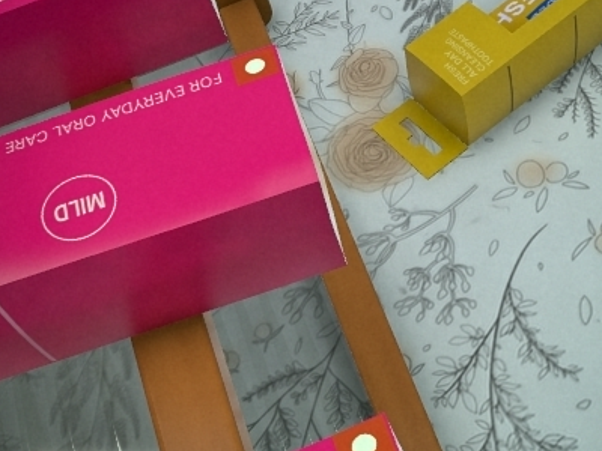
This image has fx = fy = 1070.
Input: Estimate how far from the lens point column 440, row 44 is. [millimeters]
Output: approx. 415 millimetres
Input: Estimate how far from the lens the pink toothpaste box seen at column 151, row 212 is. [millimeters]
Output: approx. 202 millimetres
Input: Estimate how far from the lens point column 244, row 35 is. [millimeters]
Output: approx. 456 millimetres
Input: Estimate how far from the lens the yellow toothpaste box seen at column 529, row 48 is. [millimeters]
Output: approx. 409 millimetres
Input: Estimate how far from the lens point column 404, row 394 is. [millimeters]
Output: approx. 356 millimetres
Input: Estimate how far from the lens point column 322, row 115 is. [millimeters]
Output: approx. 454 millimetres
